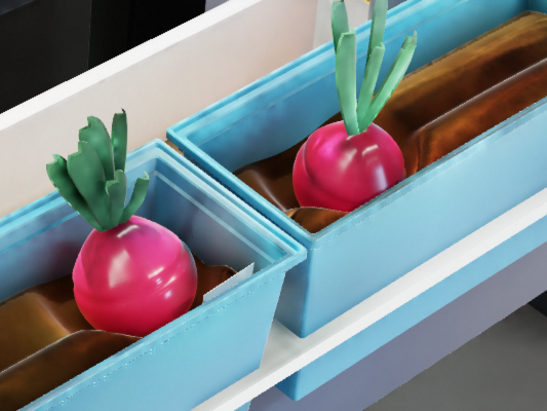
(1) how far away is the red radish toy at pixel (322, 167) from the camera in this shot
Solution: About 1.1 metres.
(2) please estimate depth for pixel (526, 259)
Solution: About 1.3 metres.
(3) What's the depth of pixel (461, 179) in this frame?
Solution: About 1.1 metres.
